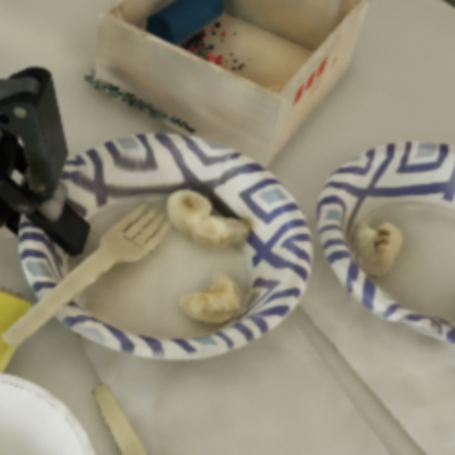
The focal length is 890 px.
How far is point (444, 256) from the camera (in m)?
0.524
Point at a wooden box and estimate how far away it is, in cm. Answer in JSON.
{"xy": [306, 24], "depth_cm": 63.2}
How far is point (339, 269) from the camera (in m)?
0.470
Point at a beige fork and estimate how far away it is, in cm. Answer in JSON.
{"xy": [35, 317], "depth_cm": 40.7}
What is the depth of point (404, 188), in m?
0.542
